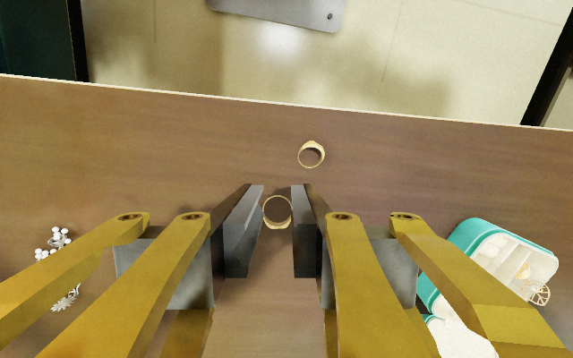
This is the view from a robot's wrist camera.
### Forward gap along the gripper's axis between gripper tips and the pearl earring at pixel (60, 238)?
1. 3.1 cm
2. 1.7 cm
3. 0.9 cm
4. 5.5 cm
1

### how much do we translate the arm in the plane normal to the approach direction to target the gold ring at pixel (320, 149)
1. left 3.1 cm; down 3.0 cm
2. left 3.1 cm; up 3.0 cm
3. right 3.1 cm; down 3.0 cm
4. right 3.1 cm; up 3.0 cm
4

### sideways move needed to align with the pearl earring at pixel (60, 238)?
1. right 16.8 cm
2. left 16.8 cm
2

### From the camera, how far is the gold ring at pixel (320, 149)?
1. 10.4 cm
2. 3.7 cm
3. 6.2 cm
4. 17.4 cm
4

### In this camera frame, is the pearl earring at pixel (60, 238) above or below where the gripper is pointing, i.e. should it move up or down?
1. down
2. up
1

